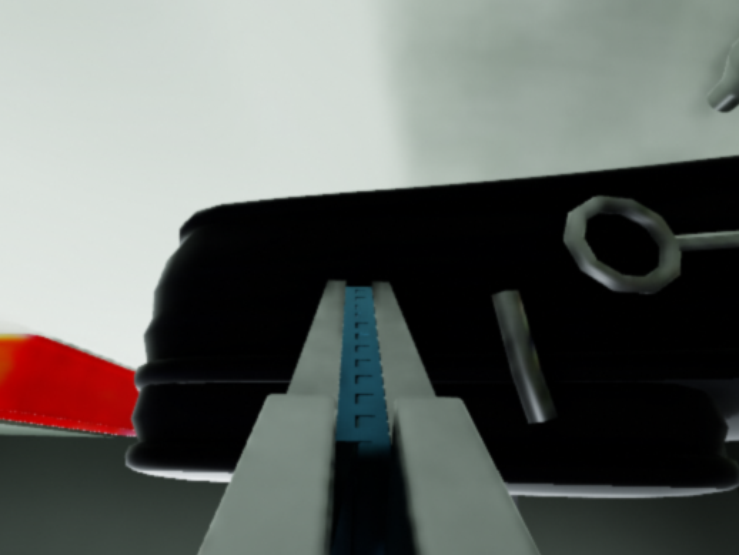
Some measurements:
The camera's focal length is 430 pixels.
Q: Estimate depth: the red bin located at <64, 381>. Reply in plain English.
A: 0.697 m, roughly.
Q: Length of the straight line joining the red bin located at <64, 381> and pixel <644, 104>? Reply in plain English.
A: It comes to 0.837 m.
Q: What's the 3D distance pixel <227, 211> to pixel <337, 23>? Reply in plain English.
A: 0.119 m or so.
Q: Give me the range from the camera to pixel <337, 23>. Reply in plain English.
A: 0.184 m, roughly.
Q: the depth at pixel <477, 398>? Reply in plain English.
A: It's about 0.083 m away.
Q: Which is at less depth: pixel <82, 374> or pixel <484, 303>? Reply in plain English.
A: Pixel <484, 303> is closer to the camera.
